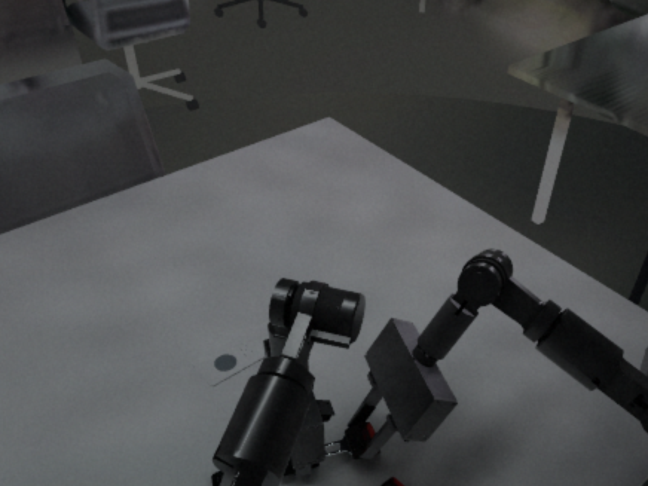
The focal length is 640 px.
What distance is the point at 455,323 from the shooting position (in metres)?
0.851

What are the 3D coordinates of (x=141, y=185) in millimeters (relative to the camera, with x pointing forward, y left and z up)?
(1600, 429, 136)

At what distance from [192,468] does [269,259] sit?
505 mm

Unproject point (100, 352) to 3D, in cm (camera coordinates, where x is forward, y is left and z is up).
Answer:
(117.5, 39.2, -19.6)

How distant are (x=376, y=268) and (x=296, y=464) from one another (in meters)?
0.580

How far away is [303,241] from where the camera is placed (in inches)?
55.94

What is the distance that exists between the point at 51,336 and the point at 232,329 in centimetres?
32.0

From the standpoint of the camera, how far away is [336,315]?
2.378 ft

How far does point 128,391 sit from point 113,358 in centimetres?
8.5

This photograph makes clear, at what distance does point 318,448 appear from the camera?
83.0 centimetres

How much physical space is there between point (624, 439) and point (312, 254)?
2.324 feet

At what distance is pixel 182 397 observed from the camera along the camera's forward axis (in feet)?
3.581

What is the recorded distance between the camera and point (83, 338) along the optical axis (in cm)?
120.5

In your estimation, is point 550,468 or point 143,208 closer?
point 550,468

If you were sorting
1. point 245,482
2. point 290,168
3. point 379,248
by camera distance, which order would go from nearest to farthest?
point 245,482 < point 379,248 < point 290,168

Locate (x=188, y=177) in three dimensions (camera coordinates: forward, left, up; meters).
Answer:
(1.626, 0.327, 0.157)

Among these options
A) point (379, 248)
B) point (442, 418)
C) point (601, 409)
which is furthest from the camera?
point (379, 248)

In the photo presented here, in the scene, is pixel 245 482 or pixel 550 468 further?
pixel 550 468

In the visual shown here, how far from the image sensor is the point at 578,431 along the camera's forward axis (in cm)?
101.0

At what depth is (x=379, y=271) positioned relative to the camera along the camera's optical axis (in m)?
1.339

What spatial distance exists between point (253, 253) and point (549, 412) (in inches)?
26.94

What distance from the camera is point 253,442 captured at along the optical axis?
62.0 centimetres

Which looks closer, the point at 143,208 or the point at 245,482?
the point at 245,482
